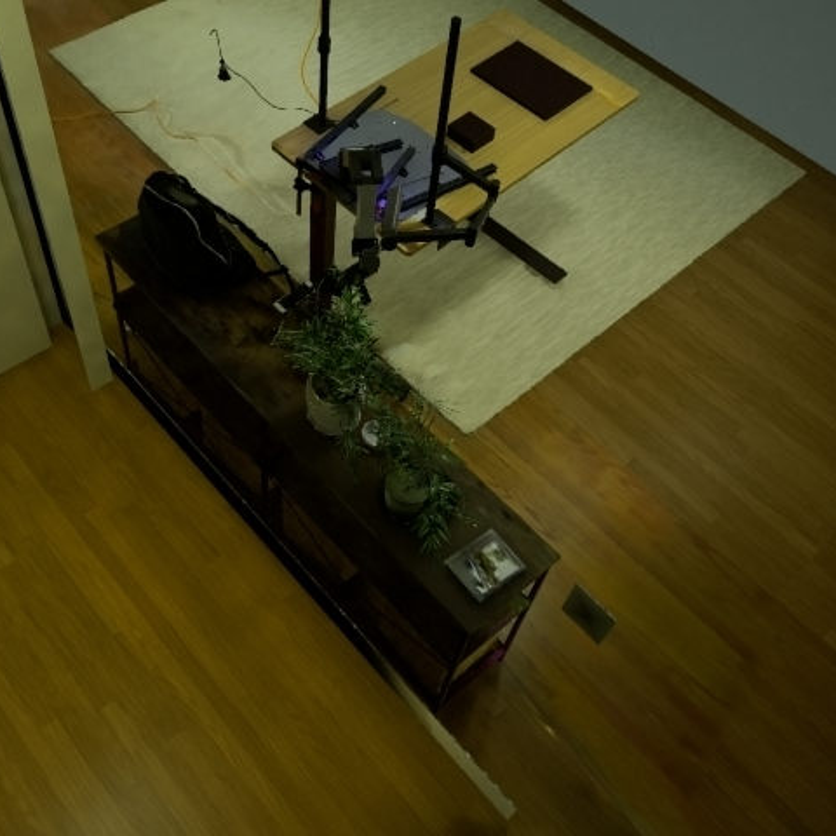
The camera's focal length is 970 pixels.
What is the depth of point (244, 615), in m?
3.298
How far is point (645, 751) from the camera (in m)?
3.110
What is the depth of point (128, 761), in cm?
300.4
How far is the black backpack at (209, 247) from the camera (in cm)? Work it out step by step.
Physical size ≈ 28.4 cm
Edges: (179, 287), (234, 216)
Apparent size = √((234 - 179)² + (287 - 216)²) = 90 px
Depth = focal length × physical size / apparent size = 970 × 28.4 / 90 = 306.1 cm
